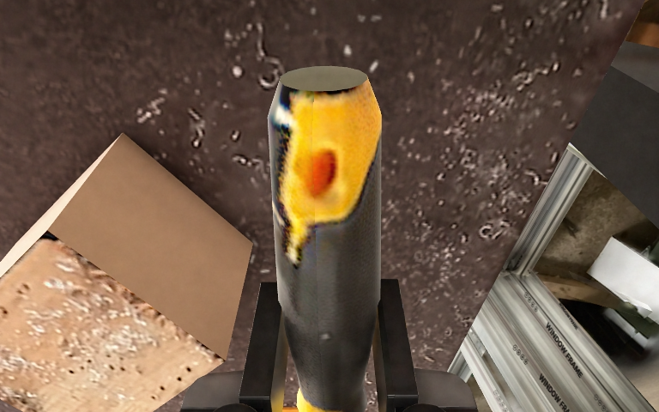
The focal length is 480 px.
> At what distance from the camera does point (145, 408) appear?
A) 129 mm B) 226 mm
B
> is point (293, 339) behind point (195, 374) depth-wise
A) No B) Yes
A
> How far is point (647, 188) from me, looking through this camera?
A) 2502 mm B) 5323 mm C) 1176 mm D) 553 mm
D
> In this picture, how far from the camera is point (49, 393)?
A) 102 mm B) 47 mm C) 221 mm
C
